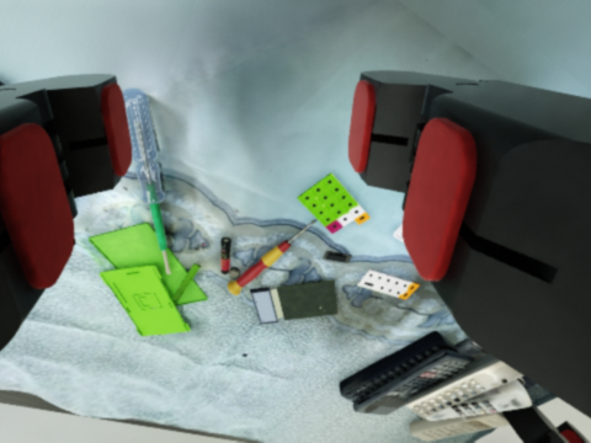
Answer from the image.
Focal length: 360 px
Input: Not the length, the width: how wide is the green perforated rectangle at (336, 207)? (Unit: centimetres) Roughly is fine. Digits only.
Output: 4
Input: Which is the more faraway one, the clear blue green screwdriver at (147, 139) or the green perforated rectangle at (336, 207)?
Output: green perforated rectangle
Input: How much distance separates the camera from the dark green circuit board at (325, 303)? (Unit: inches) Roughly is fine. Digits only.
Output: 16
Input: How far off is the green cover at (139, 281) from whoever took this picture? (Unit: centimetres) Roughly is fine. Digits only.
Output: 38
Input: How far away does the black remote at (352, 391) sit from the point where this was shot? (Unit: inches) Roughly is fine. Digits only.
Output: 19
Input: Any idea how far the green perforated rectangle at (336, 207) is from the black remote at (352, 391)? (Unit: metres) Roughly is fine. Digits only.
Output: 0.30
